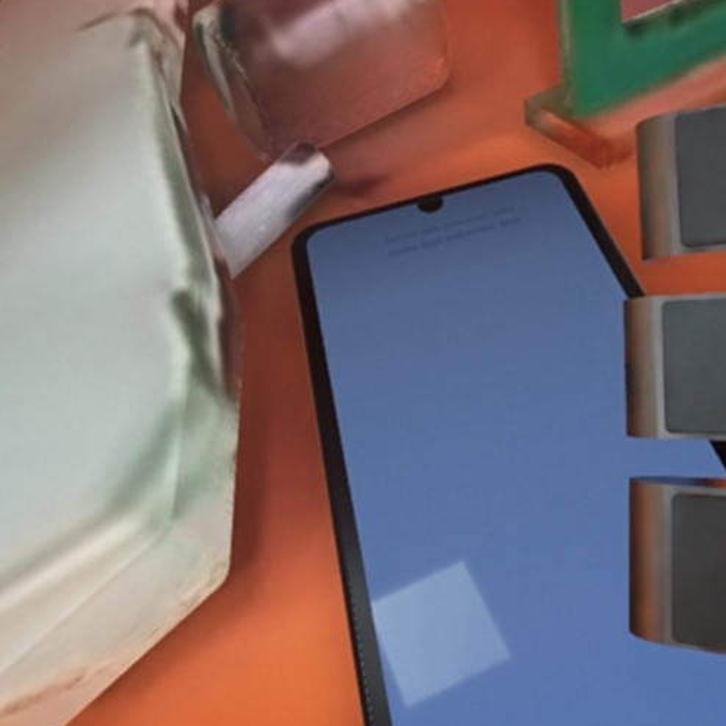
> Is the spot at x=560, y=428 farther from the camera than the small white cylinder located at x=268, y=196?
No.
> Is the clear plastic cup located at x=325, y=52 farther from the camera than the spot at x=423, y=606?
Yes.
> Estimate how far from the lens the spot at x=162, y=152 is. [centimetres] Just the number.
21.4
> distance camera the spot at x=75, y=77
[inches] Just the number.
10.3
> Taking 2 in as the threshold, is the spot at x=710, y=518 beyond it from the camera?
Yes.
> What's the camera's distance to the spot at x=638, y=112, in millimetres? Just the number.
231
